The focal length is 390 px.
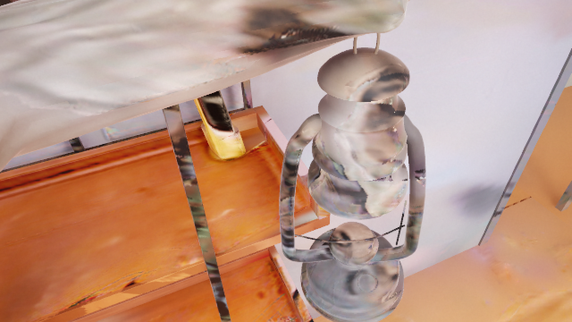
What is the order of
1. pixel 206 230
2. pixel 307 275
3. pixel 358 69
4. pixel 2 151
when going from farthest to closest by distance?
pixel 307 275 > pixel 206 230 > pixel 358 69 > pixel 2 151

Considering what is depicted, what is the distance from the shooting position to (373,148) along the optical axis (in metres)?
0.328

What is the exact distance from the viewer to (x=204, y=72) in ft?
0.704

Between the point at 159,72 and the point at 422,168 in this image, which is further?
the point at 422,168

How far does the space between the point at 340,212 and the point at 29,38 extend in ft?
0.913

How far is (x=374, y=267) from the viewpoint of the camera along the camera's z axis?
18.92 inches

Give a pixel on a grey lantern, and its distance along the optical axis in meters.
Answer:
(365,158), 0.331 meters

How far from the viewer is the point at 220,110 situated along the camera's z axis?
1.861ft

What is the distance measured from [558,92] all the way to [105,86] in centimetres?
130.0

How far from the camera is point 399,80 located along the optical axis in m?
0.300

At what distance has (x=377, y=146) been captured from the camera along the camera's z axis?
0.327 metres

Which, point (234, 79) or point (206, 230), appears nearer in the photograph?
point (234, 79)

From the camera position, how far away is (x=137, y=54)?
0.195 metres

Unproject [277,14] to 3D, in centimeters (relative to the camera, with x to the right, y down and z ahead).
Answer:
(-0.5, -8.0, 21.3)

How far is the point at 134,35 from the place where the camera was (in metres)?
0.192

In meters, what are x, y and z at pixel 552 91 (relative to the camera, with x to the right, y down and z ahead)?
(0.775, -0.201, 1.122)

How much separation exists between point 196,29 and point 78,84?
0.064m

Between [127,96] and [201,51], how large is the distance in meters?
0.045
